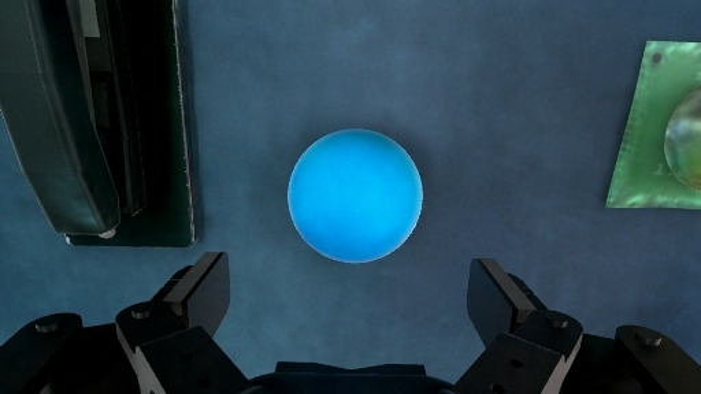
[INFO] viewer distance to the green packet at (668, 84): 21 centimetres
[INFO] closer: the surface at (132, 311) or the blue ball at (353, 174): the surface at (132, 311)
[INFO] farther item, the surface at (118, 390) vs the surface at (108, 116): the surface at (108, 116)
